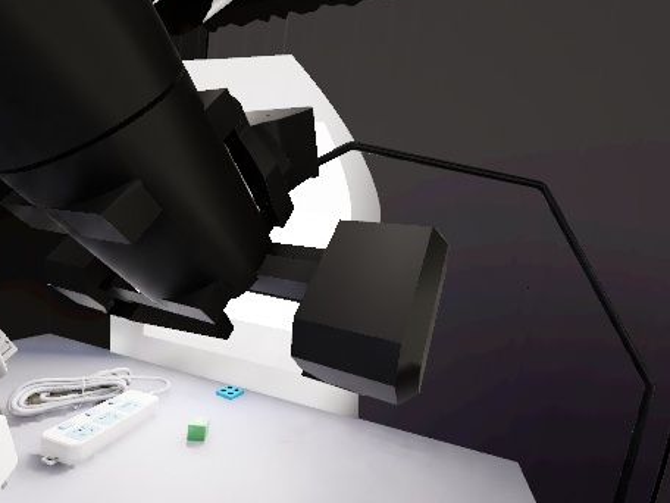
Quick one: depth of the coiled power strip cable @ (65, 393), in centimetres? A rough figure will do.
=> 52
Which one's nearer, point (238, 481) or point (287, 449)?
=> point (238, 481)
the depth at the white power strip @ (66, 437), in centimetres? A rough figure will do.
=> 39
